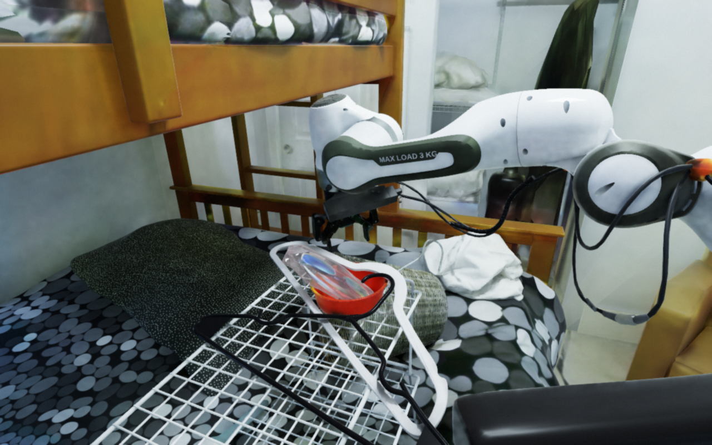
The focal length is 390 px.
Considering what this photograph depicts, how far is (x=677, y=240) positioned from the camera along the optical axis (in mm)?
1908

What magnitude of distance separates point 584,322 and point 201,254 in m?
2.079

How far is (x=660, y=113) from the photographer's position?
5.698 ft

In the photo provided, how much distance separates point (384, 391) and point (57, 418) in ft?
2.607

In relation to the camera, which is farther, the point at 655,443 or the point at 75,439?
the point at 75,439

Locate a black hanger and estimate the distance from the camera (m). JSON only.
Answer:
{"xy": [204, 327], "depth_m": 0.579}

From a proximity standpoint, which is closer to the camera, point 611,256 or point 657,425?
point 657,425

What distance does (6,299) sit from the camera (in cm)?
127.1

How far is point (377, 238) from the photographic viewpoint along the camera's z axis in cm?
247.7

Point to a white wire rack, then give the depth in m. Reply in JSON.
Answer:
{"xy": [395, 440], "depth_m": 0.612}

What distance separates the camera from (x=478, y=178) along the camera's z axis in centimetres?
233.9

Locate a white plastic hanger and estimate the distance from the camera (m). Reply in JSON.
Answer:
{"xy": [410, 333], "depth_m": 0.509}

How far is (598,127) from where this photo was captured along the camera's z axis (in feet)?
1.654

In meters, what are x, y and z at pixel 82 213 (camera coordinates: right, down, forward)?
(-1.022, -0.034, 1.473)

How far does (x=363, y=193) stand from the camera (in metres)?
0.771

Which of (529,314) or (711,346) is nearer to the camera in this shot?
(529,314)

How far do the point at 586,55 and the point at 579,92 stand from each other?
1.943 meters

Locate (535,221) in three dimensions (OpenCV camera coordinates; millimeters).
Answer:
(1140, -9, 2504)

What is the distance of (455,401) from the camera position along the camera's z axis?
17.9cm

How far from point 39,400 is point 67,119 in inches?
33.53
